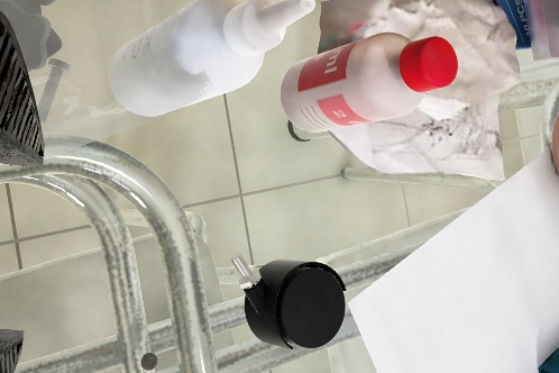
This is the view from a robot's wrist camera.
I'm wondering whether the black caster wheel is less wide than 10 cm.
Yes.
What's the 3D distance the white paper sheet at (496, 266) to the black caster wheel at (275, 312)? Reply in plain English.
It's about 19.4 cm.
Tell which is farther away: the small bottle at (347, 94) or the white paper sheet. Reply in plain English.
Looks like the white paper sheet.
